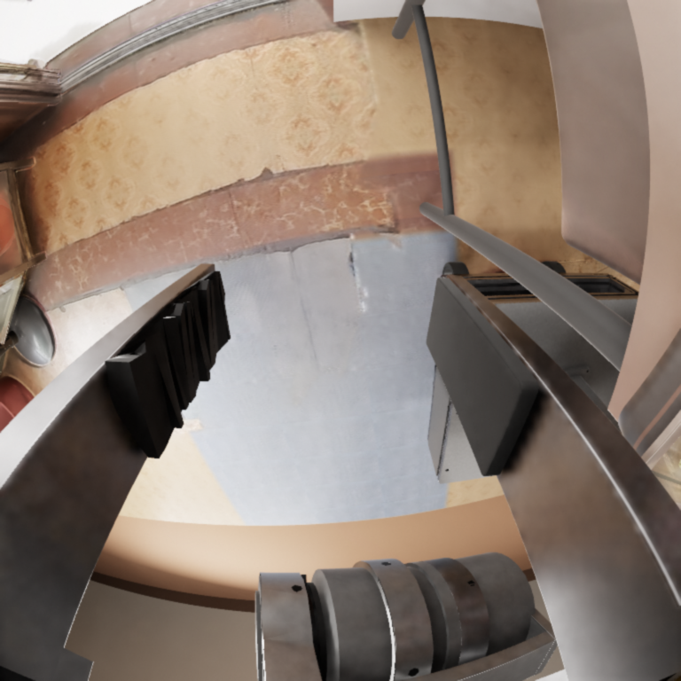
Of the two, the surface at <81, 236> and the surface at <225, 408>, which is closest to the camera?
the surface at <81, 236>

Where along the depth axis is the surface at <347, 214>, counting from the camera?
~905 mm

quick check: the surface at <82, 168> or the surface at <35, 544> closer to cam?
the surface at <35, 544>

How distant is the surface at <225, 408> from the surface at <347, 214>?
~827 mm

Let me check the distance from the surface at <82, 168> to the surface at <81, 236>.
~234 mm

